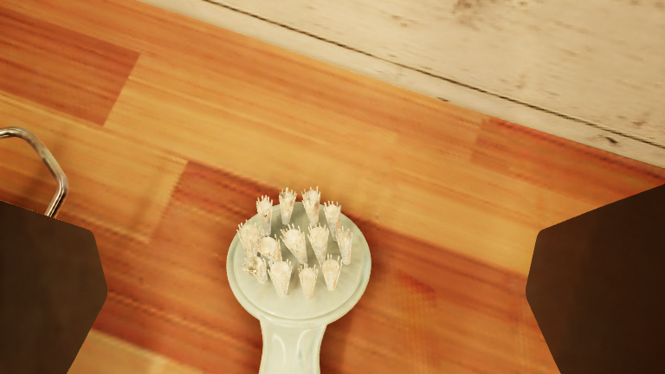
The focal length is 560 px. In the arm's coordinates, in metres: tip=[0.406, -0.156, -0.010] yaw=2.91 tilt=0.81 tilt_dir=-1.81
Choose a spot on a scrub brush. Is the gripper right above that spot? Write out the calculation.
Scrub brush: pixel (293, 278)
Going straight down, the gripper lands at: (319, 303)
Offset right in the image ≈ -0.008 m
Offset up in the image ≈ 0.007 m
Image right, in the arm's axes = (cos(yaw), sin(yaw)) = (cos(2.91), sin(2.91)) = (-0.973, 0.230)
Image up, in the arm's axes = (-sin(yaw), cos(yaw)) = (-0.230, -0.973)
Move = offset right · image right + offset up · image up = -0.008 · (-0.973, 0.230) + 0.007 · (-0.230, -0.973) = (0.006, -0.009) m
Target = tip + move = (0.406, -0.156) + (0.006, -0.009) = (0.412, -0.165) m
Distance to move = √(0.006² + (-0.009)²) = 0.011 m
Lined up (within 0.02 m)? 0.011 < 0.02, so yes
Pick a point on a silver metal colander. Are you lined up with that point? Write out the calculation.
Silver metal colander: pixel (58, 177)
Going straight down, the gripper lands at: (319, 303)
Offset right in the image ≈ -0.068 m
Offset up in the image ≈ 0.031 m
Image right, in the arm's axes = (cos(yaw), sin(yaw)) = (cos(2.91), sin(2.91)) = (-0.973, 0.230)
Image up, in the arm's axes = (-sin(yaw), cos(yaw)) = (-0.230, -0.973)
Move = offset right · image right + offset up · image up = -0.068 · (-0.973, 0.230) + 0.031 · (-0.230, -0.973) = (0.059, -0.046) m
Target = tip + move = (0.406, -0.156) + (0.059, -0.046) = (0.465, -0.202) m
Distance to move = √(0.059² + (-0.046)²) = 0.075 m
Lined up (within 0.02 m)? 0.075 ≥ 0.02, so no
